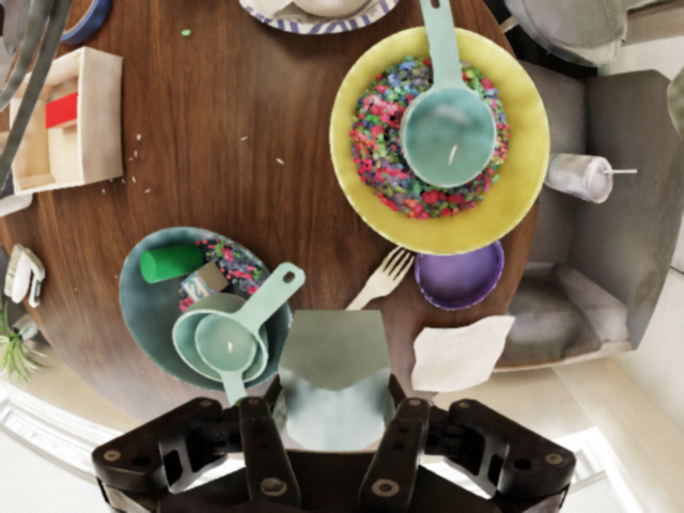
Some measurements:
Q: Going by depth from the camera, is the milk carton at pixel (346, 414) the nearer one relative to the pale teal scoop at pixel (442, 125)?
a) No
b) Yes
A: b
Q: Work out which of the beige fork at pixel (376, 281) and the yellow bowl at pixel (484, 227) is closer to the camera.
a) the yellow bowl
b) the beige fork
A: a
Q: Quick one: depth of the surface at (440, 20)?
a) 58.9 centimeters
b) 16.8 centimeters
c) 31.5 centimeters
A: b
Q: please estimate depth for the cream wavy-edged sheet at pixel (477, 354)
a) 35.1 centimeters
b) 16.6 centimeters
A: a
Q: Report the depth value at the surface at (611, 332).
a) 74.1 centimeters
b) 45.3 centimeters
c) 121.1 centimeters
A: a
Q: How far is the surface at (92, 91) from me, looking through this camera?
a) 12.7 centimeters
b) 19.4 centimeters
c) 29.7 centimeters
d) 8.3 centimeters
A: b
